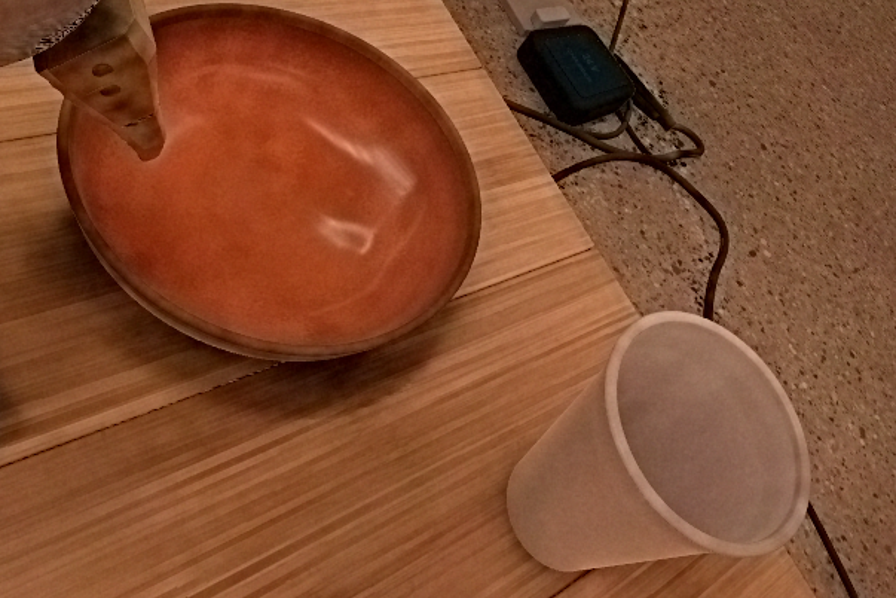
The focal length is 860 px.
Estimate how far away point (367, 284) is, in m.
0.45
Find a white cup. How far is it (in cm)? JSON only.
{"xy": [626, 463], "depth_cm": 32.8}
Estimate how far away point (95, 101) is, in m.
0.30
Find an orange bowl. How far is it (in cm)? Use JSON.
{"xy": [321, 153], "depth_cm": 49.0}
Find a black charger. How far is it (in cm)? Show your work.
Location: (590, 70)
Edges: (532, 15), (605, 115)
Apparent span = sqrt((605 - 532)^2 + (115 - 15)^2) = 124 px
Actual span ≈ 21.4 cm
Distance = focal length * actual span / apparent span = 860 * 21.4 / 124 = 148.4 cm
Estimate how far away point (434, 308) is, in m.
0.41
